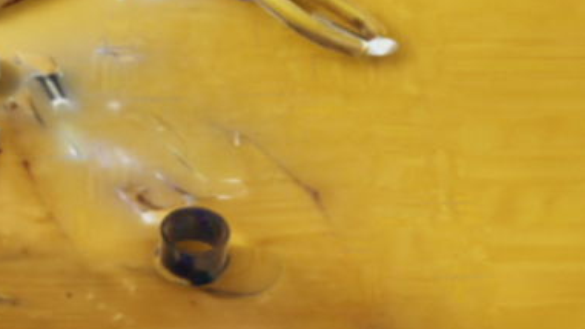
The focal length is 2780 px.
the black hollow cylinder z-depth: 4 feet
